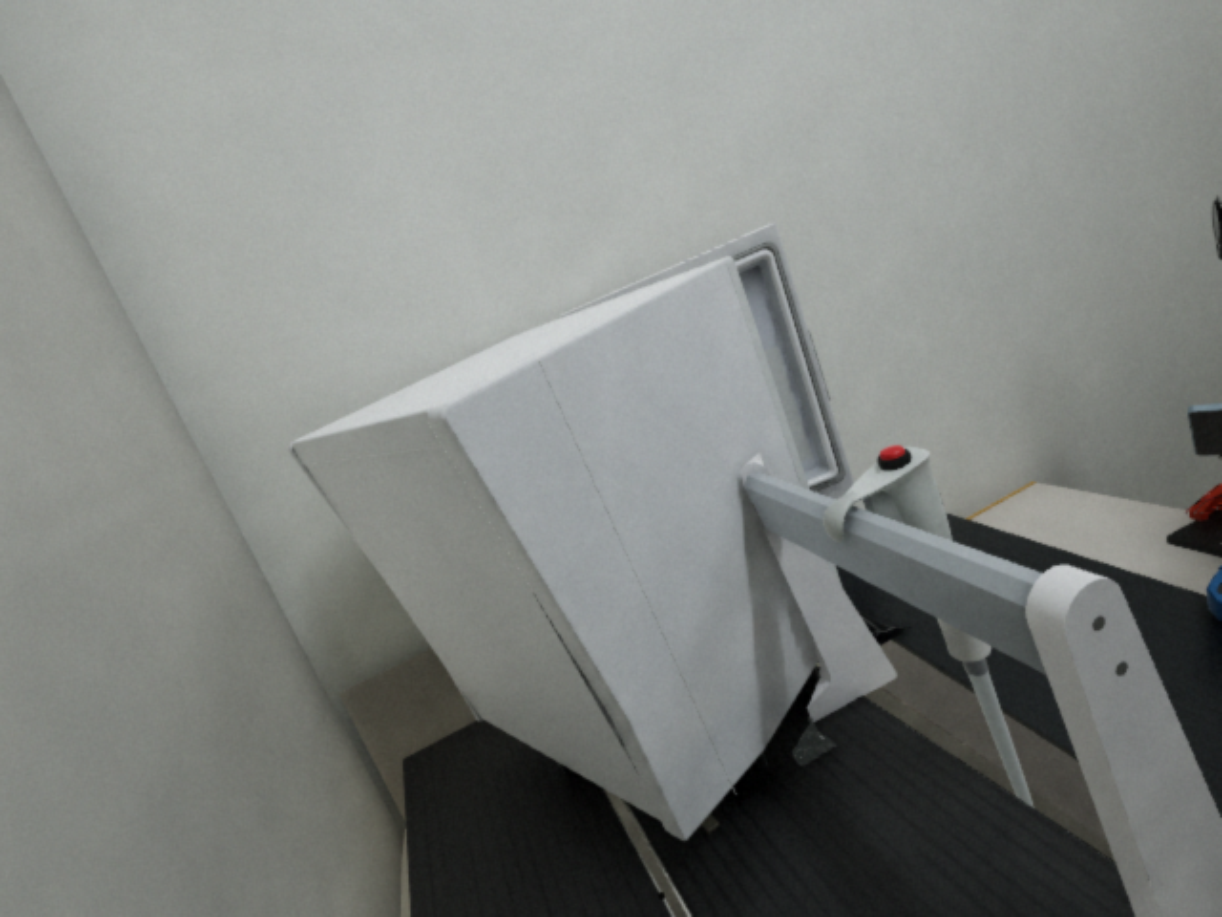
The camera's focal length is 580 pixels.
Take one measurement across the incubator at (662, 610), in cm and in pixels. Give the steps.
Real size ≈ 42.6 cm
Edge pixels: (529, 330), (750, 796)
Size in the image = √((750 − 529)² + (796 − 330)²) = 516 px
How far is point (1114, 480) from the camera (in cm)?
121.4
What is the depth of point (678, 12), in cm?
77.0
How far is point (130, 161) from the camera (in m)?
0.60
